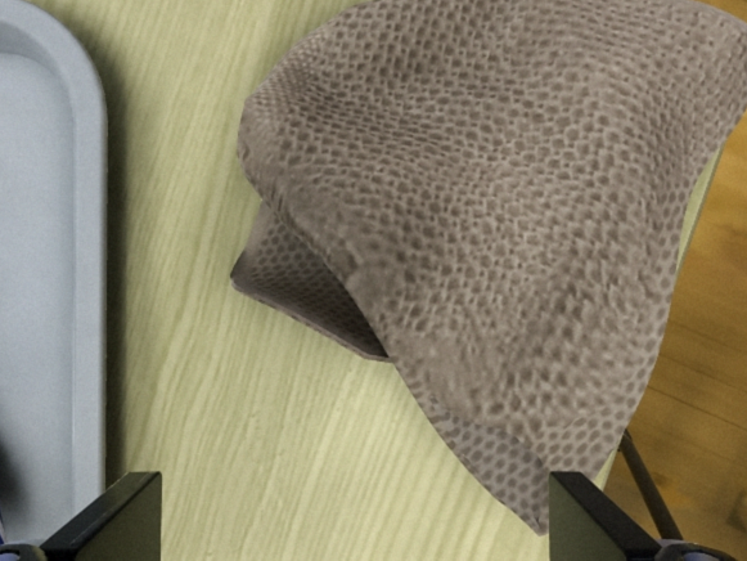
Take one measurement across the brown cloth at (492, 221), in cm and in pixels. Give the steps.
Actual span ≈ 15.3 cm
Edge pixels: (239, 128), (673, 288)
Apparent span = √((673 - 239)² + (288 - 128)²) = 463 px
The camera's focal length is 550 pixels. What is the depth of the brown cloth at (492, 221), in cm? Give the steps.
Distance from the camera = focal length · actual span / apparent span = 550 · 15.3 / 463 = 18.2 cm
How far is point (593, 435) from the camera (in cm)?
18.4
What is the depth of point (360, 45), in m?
0.199
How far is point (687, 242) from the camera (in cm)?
22.1
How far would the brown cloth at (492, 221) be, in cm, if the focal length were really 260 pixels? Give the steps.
Distance from the camera = focal length · actual span / apparent span = 260 · 15.3 / 463 = 8.6 cm
